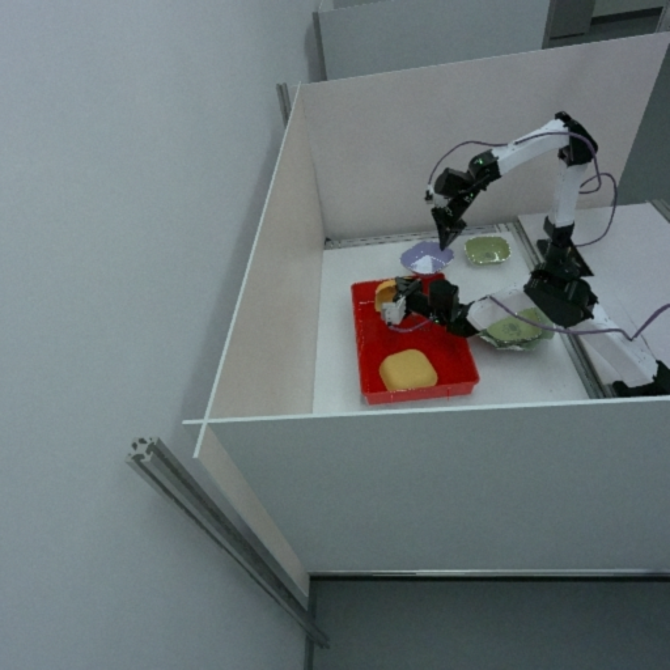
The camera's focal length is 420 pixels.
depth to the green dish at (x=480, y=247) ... 59.0 inches.
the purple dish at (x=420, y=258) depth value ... 52.6 inches.
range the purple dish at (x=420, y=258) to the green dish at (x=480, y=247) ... 11.8 inches.
